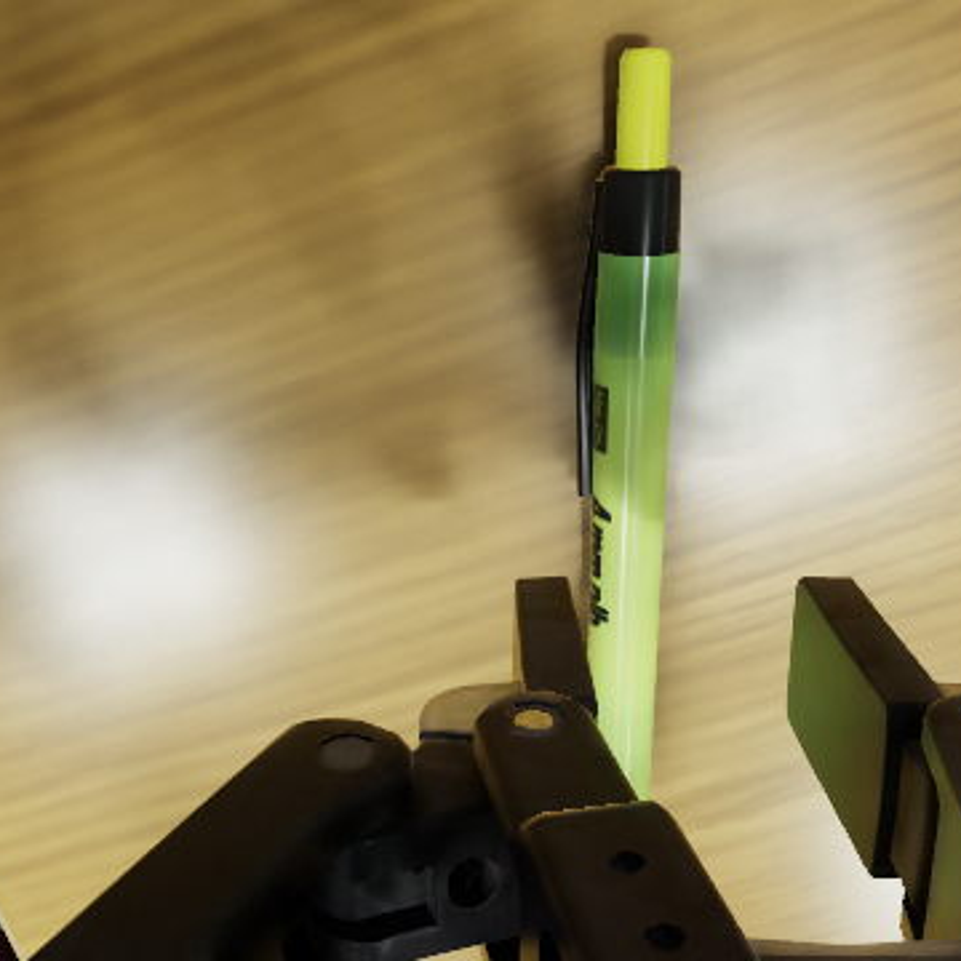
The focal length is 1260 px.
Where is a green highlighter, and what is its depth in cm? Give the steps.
Location: (639, 292)
Edge pixels: (577, 419), (669, 425)
Size in the image = sqrt((669 - 577)**2 + (425 - 419)**2) = 92 px
True size ~ 1.5 cm
Depth = focal length * true size / size in the image = 1260 * 1.5 / 92 = 20.5 cm
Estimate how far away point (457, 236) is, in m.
0.210
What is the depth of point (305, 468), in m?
0.224
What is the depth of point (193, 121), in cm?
20.6
